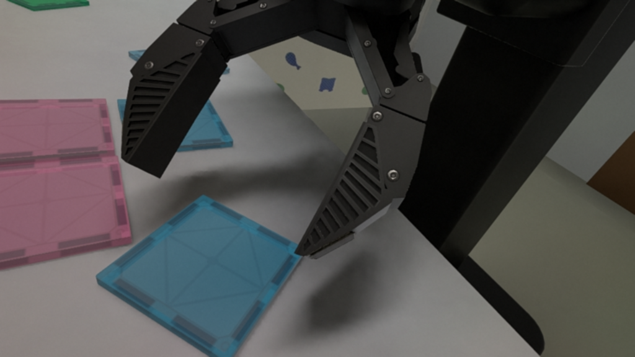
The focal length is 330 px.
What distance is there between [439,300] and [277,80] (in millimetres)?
830

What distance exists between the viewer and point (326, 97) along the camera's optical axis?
41.47 inches

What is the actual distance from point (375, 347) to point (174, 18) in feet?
1.69

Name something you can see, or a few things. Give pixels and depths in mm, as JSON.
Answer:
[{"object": "blue square tile", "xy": [211, 249], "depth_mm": 182}, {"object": "pink square tile", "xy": [31, 196], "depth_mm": 182}]

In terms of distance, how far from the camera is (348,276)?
0.20 m

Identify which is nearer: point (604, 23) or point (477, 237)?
point (604, 23)

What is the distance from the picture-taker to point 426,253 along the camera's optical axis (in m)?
0.23

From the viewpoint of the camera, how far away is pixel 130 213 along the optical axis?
0.20 meters

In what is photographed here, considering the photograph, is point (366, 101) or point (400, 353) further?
point (366, 101)

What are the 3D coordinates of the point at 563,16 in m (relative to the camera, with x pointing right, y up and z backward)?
(0.250, 0.165, -0.340)

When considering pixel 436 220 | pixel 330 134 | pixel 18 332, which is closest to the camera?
pixel 18 332

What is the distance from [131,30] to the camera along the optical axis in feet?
1.37

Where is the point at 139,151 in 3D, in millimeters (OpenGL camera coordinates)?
(-84, 13, -157)

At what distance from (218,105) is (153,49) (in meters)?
0.15

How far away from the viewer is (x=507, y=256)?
141.8cm

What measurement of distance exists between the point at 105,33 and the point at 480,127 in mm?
505

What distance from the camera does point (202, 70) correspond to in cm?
17.3

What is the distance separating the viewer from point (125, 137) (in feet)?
0.52
